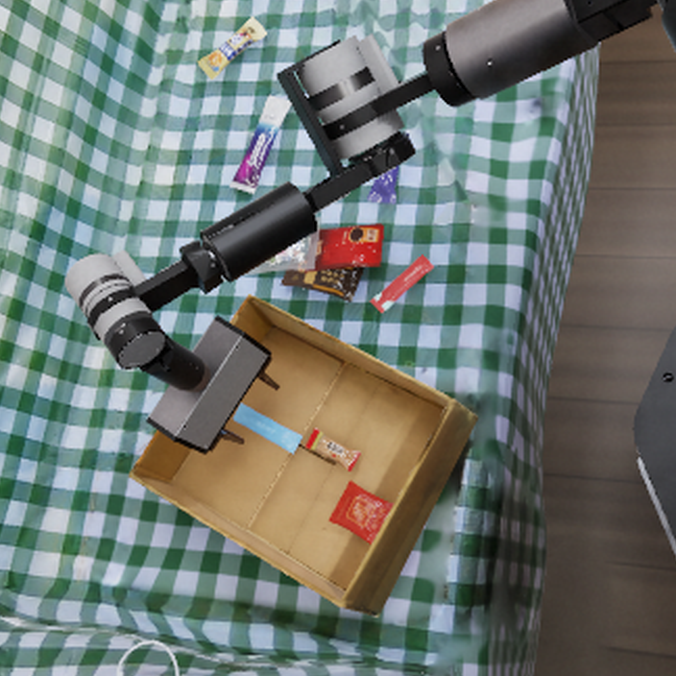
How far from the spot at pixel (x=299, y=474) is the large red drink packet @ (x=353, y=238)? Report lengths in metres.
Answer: 0.33
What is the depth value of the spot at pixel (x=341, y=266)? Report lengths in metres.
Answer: 1.36
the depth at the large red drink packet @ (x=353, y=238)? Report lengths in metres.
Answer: 1.37
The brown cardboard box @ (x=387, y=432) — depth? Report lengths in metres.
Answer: 1.27
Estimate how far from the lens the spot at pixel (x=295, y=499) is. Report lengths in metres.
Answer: 1.29
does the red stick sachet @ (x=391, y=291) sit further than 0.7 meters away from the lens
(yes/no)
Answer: yes
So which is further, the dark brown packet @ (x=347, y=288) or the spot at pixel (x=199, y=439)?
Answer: dark brown packet @ (x=347, y=288)
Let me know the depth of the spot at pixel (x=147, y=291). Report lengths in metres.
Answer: 1.02
